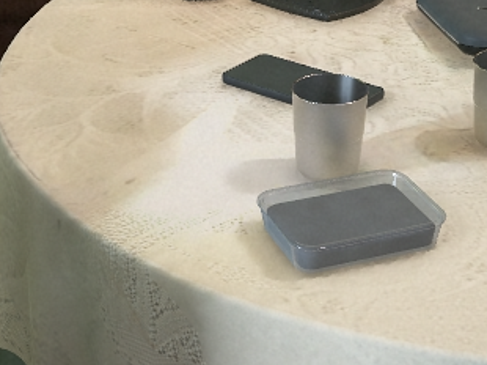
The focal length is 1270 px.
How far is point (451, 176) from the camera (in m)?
1.171
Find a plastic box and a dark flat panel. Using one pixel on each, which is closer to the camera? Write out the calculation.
Plastic box: at (314, 224), depth ~ 103.7 cm
Dark flat panel: at (322, 7), depth ~ 154.7 cm
Depths: 103.7 < 154.7
Answer: plastic box
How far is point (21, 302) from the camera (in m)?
1.293
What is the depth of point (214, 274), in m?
1.016
